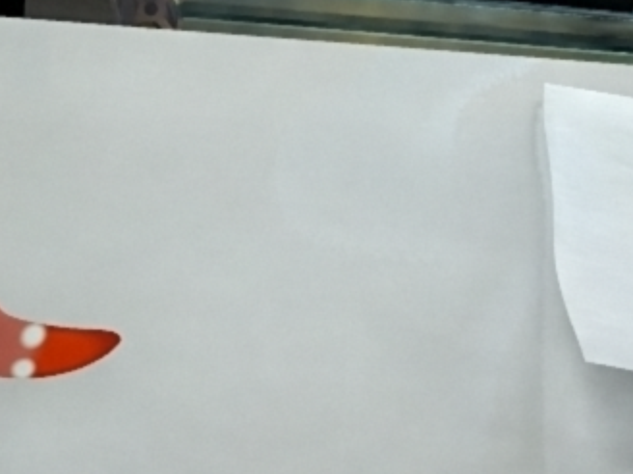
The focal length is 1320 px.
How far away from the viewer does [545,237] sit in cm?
27.7

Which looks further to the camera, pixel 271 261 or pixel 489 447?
pixel 271 261

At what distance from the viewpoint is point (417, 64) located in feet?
1.244

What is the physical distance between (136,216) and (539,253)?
3.23 inches

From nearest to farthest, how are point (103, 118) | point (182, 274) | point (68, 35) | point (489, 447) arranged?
1. point (489, 447)
2. point (182, 274)
3. point (103, 118)
4. point (68, 35)

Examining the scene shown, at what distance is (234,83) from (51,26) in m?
0.059

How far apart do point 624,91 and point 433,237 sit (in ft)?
0.463

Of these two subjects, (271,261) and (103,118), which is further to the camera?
(103,118)

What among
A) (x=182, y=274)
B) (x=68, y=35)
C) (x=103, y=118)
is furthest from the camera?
(x=68, y=35)

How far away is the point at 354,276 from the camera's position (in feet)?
0.809

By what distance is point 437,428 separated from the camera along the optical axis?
0.665ft

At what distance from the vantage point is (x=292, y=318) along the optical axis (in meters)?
0.228

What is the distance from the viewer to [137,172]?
0.276m

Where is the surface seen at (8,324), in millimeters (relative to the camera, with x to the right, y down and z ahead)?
(-36, 10, 155)

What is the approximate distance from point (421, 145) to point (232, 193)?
2.47 inches

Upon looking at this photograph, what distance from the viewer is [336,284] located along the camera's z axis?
24.3cm

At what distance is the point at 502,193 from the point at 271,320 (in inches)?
3.53

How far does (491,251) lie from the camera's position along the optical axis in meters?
0.266

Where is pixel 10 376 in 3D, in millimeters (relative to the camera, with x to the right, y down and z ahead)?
(-34, 15, 146)

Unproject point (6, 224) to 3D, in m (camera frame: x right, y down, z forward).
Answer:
(-0.058, -0.002, 0.244)

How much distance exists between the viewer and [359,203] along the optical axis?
0.279m

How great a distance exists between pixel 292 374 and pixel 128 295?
0.114 feet
